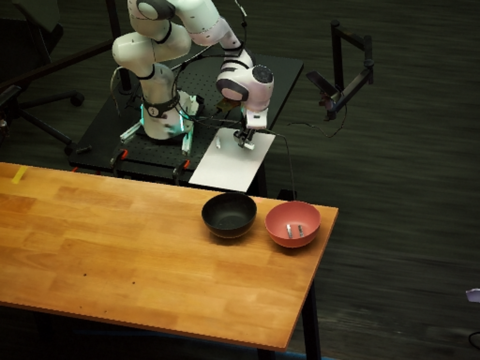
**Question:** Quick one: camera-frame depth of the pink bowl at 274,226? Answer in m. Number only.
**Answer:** 4.12

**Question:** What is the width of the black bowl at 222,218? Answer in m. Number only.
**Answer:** 0.17

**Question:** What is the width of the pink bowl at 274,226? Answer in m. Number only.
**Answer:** 0.17

